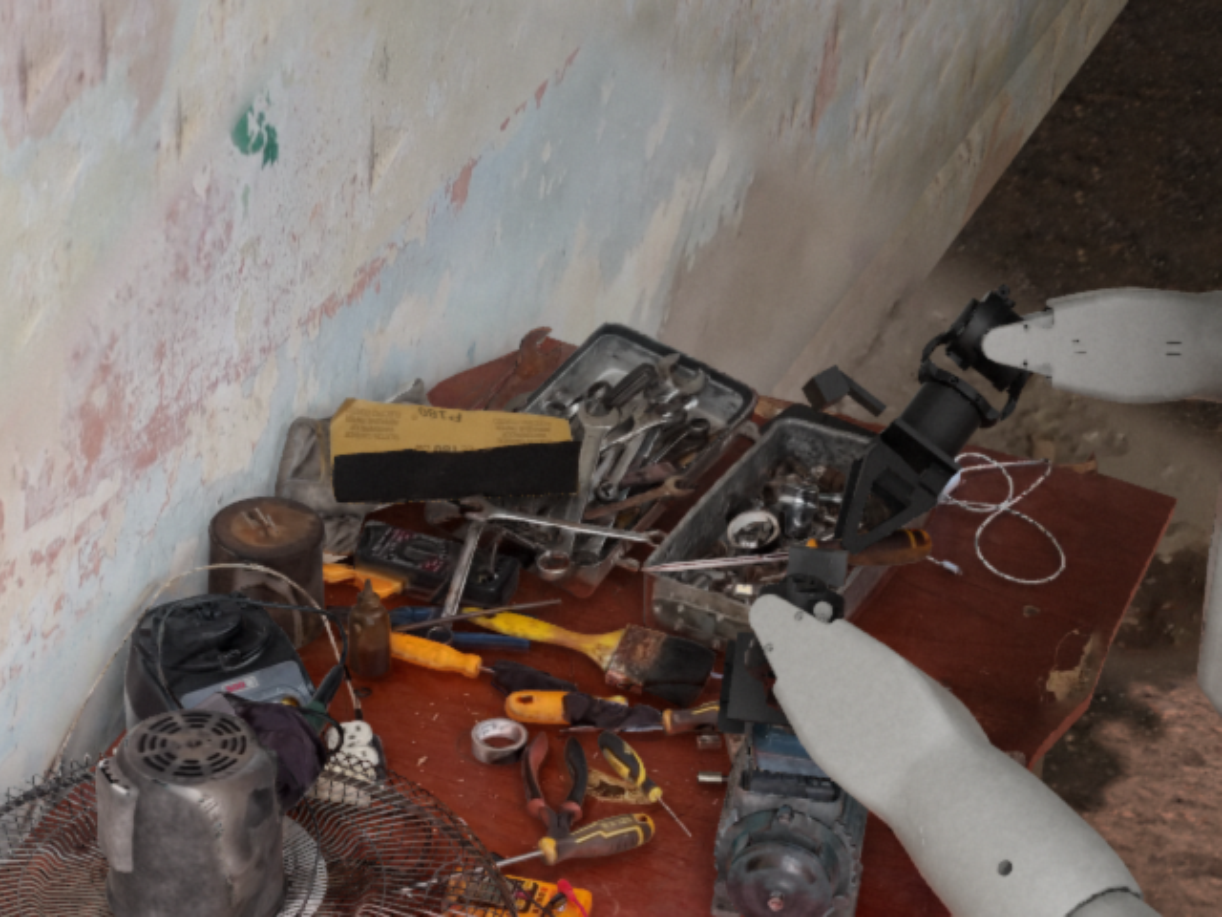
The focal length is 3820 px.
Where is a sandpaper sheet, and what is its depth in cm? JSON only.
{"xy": [361, 440], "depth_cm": 330.6}
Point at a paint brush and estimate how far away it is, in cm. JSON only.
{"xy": [617, 652], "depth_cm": 317.3}
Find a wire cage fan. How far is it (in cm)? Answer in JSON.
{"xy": [168, 797], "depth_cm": 263.2}
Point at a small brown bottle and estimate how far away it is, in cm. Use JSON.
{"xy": [361, 633], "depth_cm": 313.8}
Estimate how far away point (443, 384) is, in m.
3.587
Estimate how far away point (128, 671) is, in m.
3.033
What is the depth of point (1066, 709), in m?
3.159
